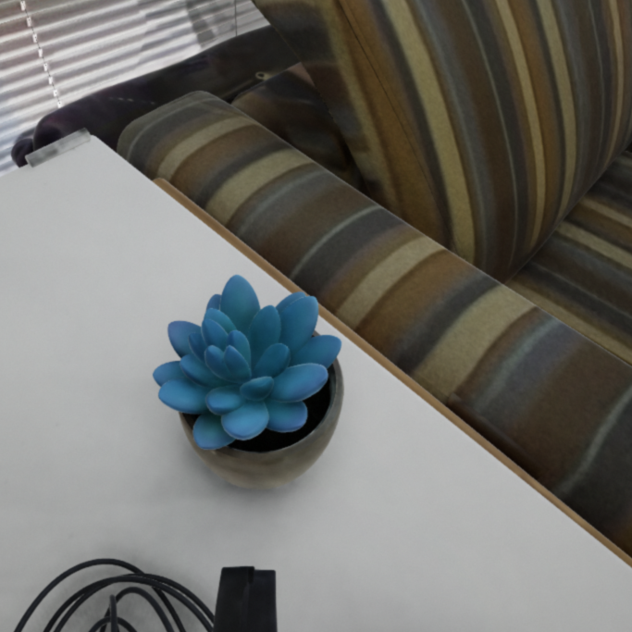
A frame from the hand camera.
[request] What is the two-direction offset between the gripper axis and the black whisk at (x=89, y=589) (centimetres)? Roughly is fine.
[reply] left: 5; down: 3
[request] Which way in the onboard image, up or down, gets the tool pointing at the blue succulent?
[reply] up
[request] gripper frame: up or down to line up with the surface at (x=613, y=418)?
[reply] down
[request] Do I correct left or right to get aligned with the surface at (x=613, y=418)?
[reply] right
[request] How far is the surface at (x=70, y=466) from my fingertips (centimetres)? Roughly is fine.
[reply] 13
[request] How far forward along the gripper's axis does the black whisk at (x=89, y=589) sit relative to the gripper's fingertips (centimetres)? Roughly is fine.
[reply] 5
